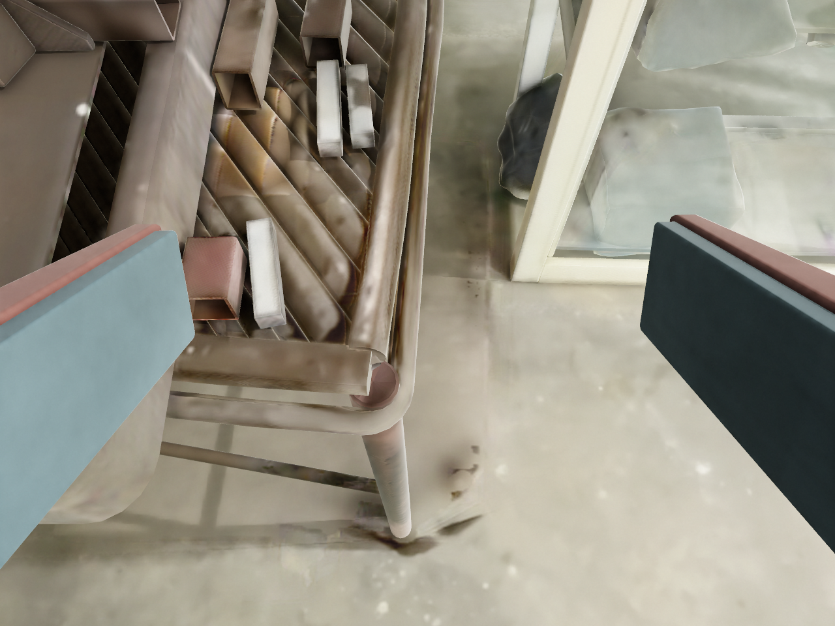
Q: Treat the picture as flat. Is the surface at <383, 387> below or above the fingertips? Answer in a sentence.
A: The surface at <383, 387> appears below the fingertips in the picture.
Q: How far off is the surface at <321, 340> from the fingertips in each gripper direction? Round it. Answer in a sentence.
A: The hand-frame displacement from the fingertips to the surface at <321, 340> is 2 inches left, 4 inches down and 6 inches forward.
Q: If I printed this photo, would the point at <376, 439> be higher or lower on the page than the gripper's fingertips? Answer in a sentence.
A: In the photo, the point at <376, 439> appears lower than the gripper's fingertips.
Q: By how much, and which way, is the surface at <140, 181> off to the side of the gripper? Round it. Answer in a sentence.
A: The side offset from the fingertips to the surface at <140, 181> works out to 5 inches left.
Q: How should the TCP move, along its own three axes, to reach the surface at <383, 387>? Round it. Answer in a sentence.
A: The hand-frame displacement from the fingertips to the surface at <383, 387> is 1 inch left, 5 inches down and 6 inches forward.
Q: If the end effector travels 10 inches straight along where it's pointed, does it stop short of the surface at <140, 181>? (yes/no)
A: no
